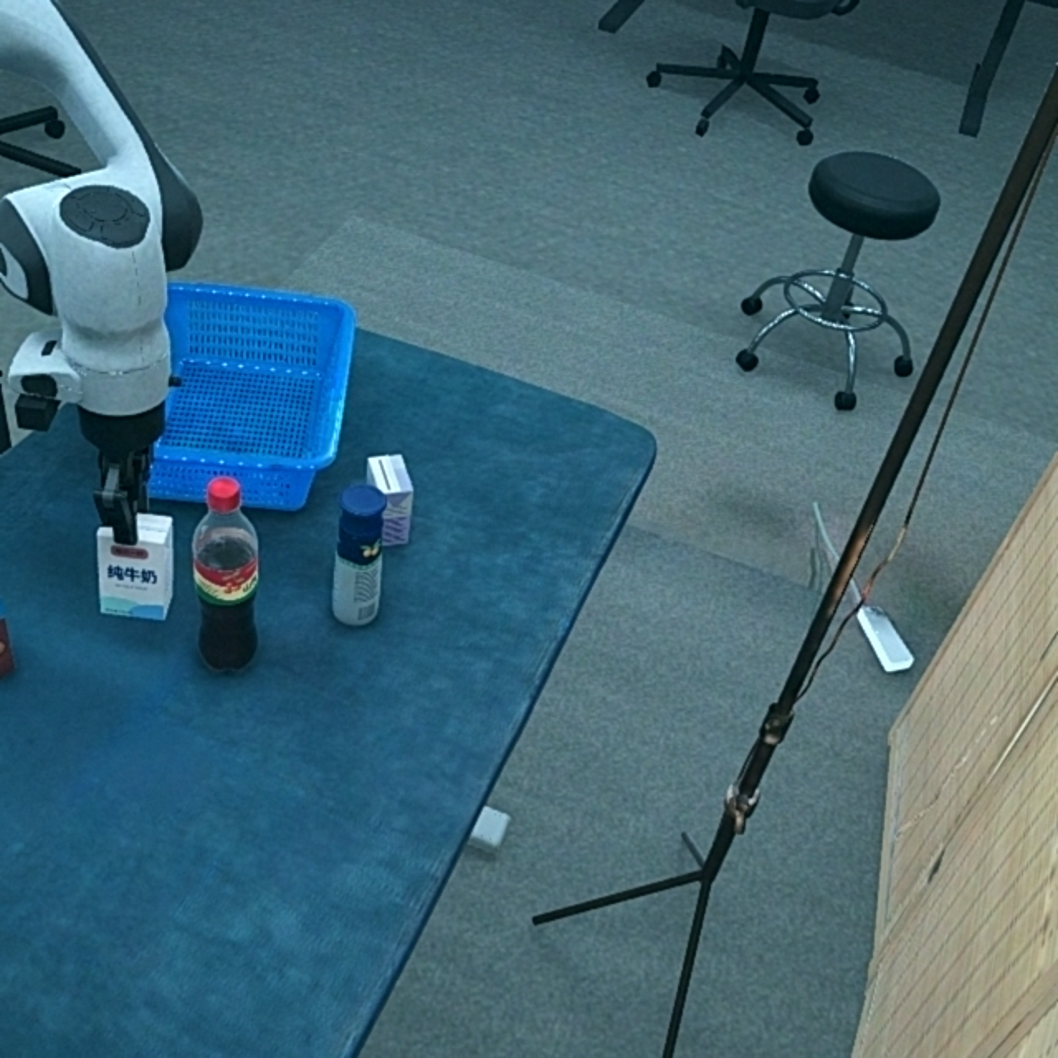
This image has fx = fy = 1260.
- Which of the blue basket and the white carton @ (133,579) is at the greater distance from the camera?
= blue basket
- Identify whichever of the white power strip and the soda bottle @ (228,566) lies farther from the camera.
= white power strip
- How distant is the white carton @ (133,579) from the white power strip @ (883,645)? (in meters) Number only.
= 1.75
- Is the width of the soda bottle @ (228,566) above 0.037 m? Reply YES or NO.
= YES
